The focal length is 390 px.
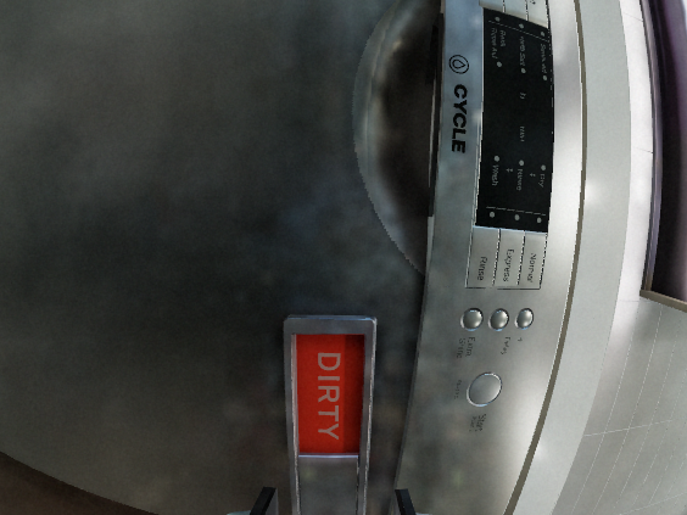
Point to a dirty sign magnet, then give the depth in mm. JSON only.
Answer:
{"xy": [320, 503], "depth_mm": 212}

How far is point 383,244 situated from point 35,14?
0.305 metres

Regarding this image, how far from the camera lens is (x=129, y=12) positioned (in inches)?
7.17

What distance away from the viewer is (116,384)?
216mm

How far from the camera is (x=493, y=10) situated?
0.170 metres

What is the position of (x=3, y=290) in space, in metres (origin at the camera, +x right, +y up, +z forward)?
(-0.255, -0.024, 0.211)

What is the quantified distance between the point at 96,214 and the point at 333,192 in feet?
0.469

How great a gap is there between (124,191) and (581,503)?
1426mm

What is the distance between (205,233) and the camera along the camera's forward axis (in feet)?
0.651

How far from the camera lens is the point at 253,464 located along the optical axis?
0.731ft

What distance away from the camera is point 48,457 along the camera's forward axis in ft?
0.764

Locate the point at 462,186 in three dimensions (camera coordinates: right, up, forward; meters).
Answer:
(0.058, 0.034, 0.181)

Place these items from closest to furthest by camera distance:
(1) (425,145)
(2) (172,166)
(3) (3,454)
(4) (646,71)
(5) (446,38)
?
(5) (446,38), (2) (172,166), (1) (425,145), (3) (3,454), (4) (646,71)

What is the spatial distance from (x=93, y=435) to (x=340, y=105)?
11.06 inches

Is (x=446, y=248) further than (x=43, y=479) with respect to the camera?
No

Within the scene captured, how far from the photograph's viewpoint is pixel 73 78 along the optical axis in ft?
0.618

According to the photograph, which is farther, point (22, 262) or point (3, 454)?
point (3, 454)

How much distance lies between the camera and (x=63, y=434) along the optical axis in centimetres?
22.7
